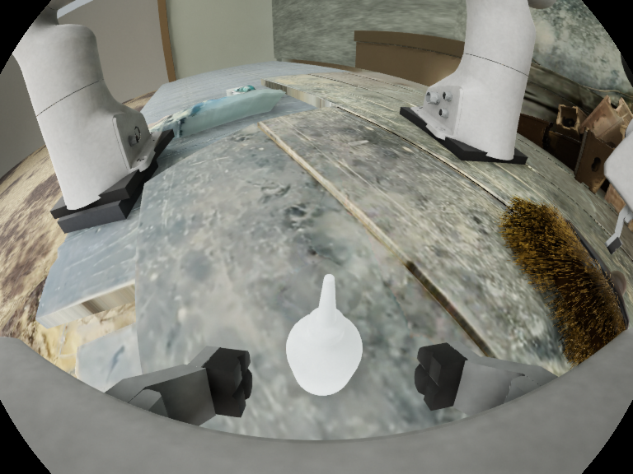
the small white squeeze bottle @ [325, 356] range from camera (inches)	2.9
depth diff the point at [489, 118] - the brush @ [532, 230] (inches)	4.2
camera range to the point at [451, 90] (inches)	11.5
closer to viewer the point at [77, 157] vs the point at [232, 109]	point at [77, 157]
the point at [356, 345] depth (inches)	3.2
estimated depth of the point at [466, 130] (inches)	11.4
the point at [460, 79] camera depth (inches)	10.7
